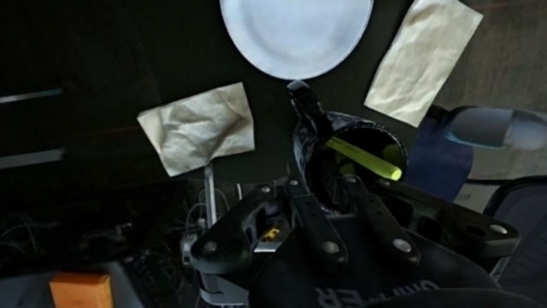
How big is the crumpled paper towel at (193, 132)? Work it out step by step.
Physical span ≈ 15.8 cm
Endpoints: (153, 145), (251, 114)
Apparent span = √((251 − 153)² + (145 − 114)²) = 103 px
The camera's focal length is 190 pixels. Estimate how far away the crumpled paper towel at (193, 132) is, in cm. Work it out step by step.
Distance = focal length × physical span ÷ apparent span = 190 × 15.8 ÷ 103 = 29.1 cm
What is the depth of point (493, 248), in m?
0.074
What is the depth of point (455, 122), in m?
0.405
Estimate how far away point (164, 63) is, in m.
0.268
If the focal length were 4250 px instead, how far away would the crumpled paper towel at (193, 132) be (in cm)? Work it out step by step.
Distance = focal length × physical span ÷ apparent span = 4250 × 15.8 ÷ 103 = 651.9 cm
